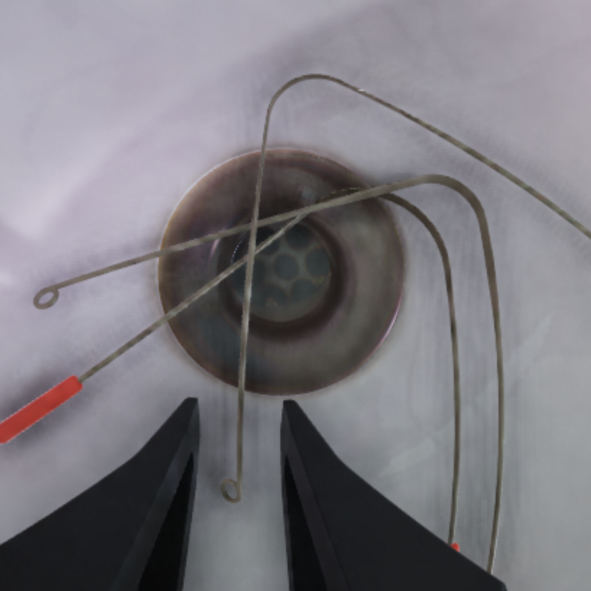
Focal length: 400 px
Which is closest to the camera between the point at (59, 0) and the bent metal wire located at (239, 441)?
(1) the bent metal wire located at (239, 441) (2) the point at (59, 0)
2
Compute the depth of the point at (29, 65) in camera coordinates.
(1) 4.8 inches (2) 2.3 inches
2
What is the depth value of the point at (192, 276)?
(1) 4.7 inches (2) 3.3 inches
1
Compare the depth of the red tipped bent wire located at (39, 403) and the point at (122, 285); which is closer to the camera?
(1) the red tipped bent wire located at (39, 403) (2) the point at (122, 285)
1
Now find how far the point at (29, 65) is from the point at (463, 65).
(1) 10.3 inches (2) 4.4 inches (3) 15.8 inches (4) 6.7 inches
2
